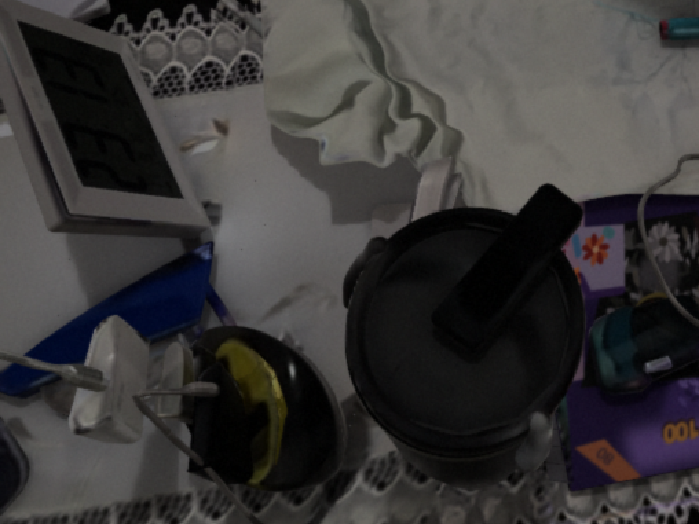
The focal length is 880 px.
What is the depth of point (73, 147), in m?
0.526
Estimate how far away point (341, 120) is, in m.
0.552
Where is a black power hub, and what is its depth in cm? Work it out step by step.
Location: (285, 431)
Endpoints: (244, 326), (309, 488)
Size in the image = sqrt((309 - 244)^2 + (488 - 326)^2) = 175 px
True size: about 10.4 cm
Depth = focal length * true size / size in the image = 880 * 10.4 / 175 = 52.3 cm
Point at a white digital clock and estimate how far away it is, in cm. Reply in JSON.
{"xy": [112, 129], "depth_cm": 56.4}
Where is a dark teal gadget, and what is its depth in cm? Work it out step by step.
Location: (651, 345)
Endpoints: (594, 366), (690, 321)
Size in the image = sqrt((690 - 594)^2 + (366 - 321)^2) = 106 px
True size: about 6.4 cm
Depth = focal length * true size / size in the image = 880 * 6.4 / 106 = 53.1 cm
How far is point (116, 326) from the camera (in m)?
0.454
